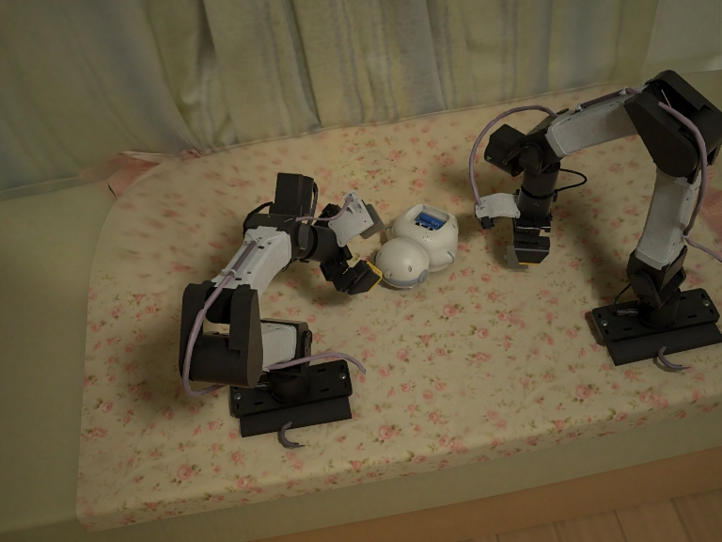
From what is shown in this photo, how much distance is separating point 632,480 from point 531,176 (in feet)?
1.954

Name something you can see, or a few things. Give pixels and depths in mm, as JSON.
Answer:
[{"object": "white rounded toy", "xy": [432, 253], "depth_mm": 1528}]

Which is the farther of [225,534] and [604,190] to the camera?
[604,190]

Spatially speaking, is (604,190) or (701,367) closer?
(701,367)

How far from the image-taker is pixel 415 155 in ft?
5.862

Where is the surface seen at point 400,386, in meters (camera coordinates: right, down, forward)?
(0.067, 0.192, 1.428)

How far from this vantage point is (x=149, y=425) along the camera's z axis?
4.597ft

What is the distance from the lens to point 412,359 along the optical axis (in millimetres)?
1462

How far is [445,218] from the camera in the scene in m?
1.572

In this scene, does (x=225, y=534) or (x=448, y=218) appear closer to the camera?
(x=225, y=534)

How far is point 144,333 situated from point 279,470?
1.248ft

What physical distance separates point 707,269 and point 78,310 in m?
1.135

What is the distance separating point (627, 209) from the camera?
1628 millimetres

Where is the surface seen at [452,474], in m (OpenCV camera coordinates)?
(0.151, 0.335, 1.409)

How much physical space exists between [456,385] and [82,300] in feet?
2.331

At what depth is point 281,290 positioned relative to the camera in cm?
158.6

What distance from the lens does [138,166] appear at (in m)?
1.792

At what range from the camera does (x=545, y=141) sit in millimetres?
1321
